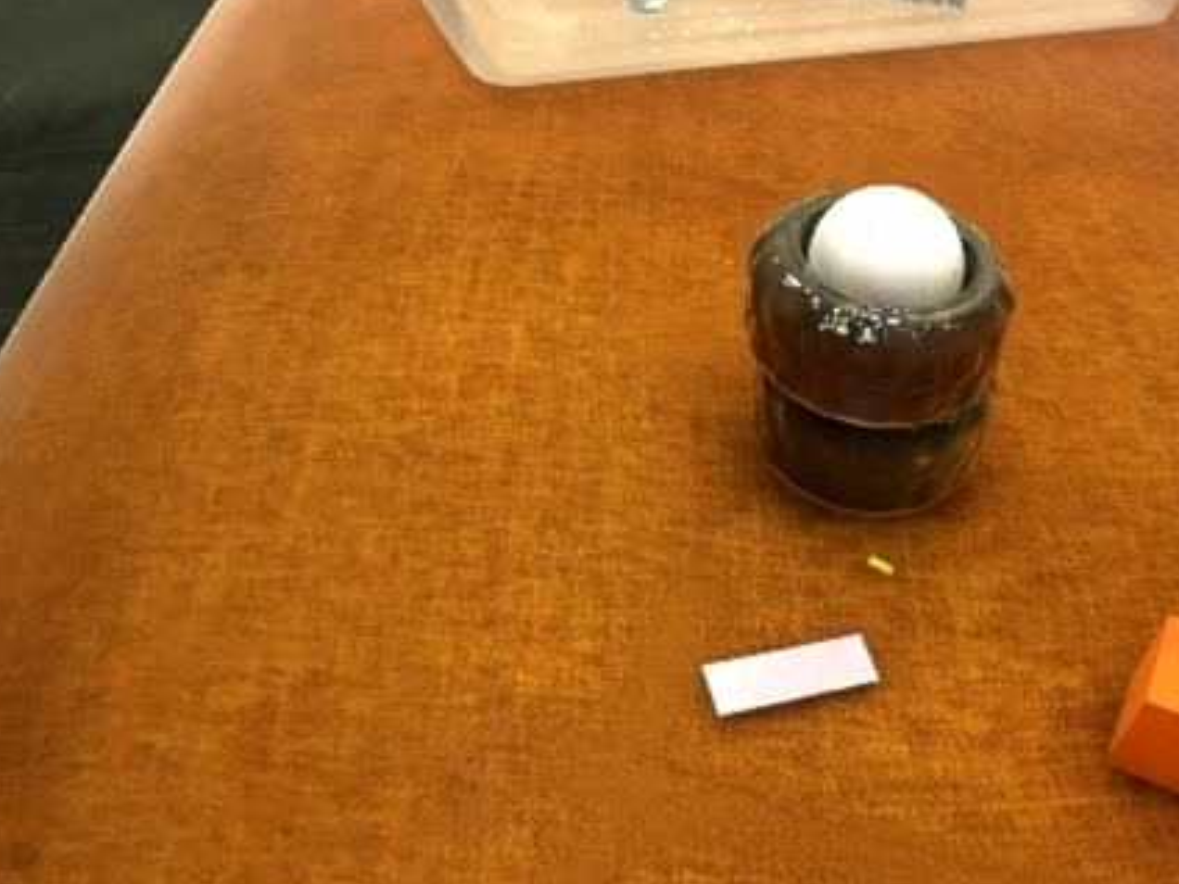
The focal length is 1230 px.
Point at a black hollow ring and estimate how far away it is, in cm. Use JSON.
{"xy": [874, 346], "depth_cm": 25.6}
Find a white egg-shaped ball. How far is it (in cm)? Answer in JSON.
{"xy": [902, 246], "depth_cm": 26.0}
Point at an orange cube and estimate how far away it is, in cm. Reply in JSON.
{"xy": [1160, 740], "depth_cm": 23.1}
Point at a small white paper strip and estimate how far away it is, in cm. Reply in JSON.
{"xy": [749, 690], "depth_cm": 25.6}
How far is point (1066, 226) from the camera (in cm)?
39.8
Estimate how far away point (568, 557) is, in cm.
28.7
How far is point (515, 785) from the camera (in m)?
0.240
